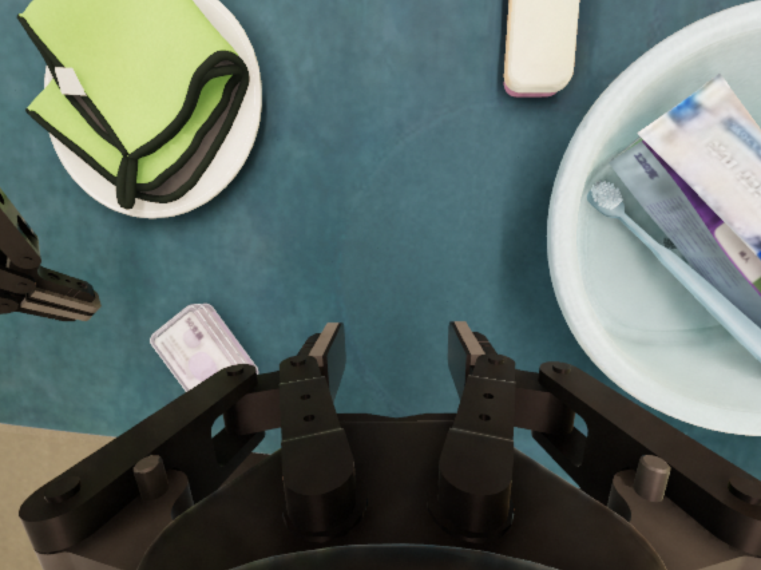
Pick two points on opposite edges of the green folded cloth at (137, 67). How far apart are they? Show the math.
Actual size ≈ 16.9 cm
Opposite edges: (62, 143), (198, 8)
Size in the image = √((198 − 62)² + (143 − 8)²) = 192 px
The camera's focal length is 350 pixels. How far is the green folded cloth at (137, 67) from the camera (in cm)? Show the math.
Depth = focal length × actual size / size in the image = 350 × 16.9 / 192 = 30.8 cm
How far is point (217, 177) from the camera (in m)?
0.305
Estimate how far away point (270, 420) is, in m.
0.110
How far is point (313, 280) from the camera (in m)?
0.322
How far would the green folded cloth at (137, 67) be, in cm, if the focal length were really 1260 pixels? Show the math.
Depth = focal length × actual size / size in the image = 1260 × 16.9 / 192 = 110.9 cm
